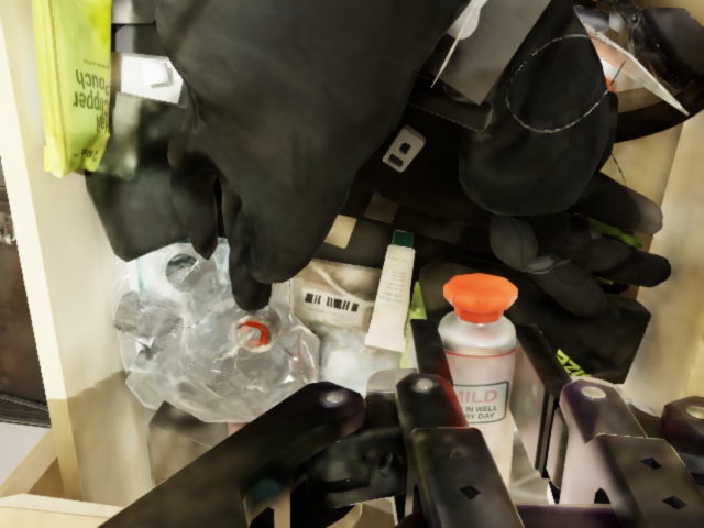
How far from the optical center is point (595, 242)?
0.289 m

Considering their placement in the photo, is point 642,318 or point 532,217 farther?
point 642,318

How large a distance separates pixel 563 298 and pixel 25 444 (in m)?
1.018

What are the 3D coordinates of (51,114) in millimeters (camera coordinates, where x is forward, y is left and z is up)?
(269, 133, 66)

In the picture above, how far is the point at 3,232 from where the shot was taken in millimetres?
776

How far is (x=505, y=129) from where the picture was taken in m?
0.202

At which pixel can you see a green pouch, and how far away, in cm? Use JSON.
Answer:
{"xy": [64, 62], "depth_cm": 27.4}

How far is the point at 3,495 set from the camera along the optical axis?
333 millimetres

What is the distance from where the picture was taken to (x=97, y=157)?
32.0 cm

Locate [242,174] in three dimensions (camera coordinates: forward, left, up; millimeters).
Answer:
(252, 45, 37)

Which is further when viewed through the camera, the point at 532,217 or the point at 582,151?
the point at 532,217

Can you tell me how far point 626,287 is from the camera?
33.9 cm

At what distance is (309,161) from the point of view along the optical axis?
214 mm

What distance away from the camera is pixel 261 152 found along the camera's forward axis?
235mm

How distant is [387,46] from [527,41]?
48 millimetres

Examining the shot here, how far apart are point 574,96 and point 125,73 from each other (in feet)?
0.793

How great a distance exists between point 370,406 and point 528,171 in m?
0.123

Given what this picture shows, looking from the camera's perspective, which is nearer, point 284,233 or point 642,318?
point 284,233
